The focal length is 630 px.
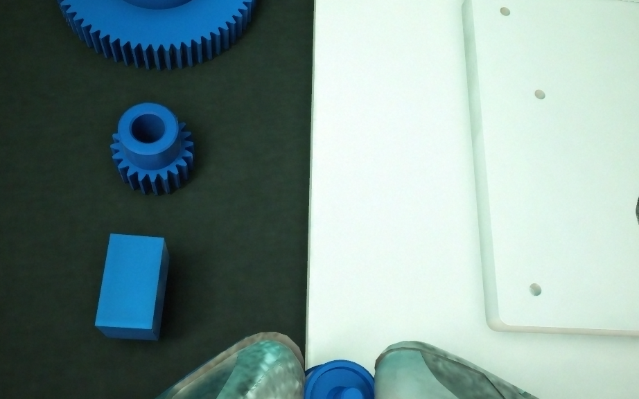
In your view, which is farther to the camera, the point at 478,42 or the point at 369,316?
the point at 478,42

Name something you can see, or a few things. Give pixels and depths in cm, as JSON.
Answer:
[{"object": "small blue toothed cylinder", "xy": [156, 154], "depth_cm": 16.2}, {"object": "blue small block", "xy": [126, 296], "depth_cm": 14.0}]

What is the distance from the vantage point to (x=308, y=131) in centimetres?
19.2

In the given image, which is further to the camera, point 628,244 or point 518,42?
point 518,42

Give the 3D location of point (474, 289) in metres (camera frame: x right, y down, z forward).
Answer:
(0.043, 0.025, 0.174)

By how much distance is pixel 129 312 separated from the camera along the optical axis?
5.48 inches

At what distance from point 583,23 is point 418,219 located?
0.286ft

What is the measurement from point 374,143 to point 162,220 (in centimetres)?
6.5

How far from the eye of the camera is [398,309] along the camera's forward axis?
169mm

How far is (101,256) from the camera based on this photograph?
17.0 cm

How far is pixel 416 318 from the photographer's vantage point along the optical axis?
0.169 meters

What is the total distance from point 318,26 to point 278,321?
92mm

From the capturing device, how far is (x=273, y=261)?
0.577ft

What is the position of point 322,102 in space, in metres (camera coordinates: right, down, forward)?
(0.001, -0.029, 0.189)

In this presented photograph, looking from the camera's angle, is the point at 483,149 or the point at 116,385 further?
the point at 483,149

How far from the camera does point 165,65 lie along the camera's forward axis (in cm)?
19.4

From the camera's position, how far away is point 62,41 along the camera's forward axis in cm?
19.2

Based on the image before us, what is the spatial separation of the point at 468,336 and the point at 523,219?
0.035 metres
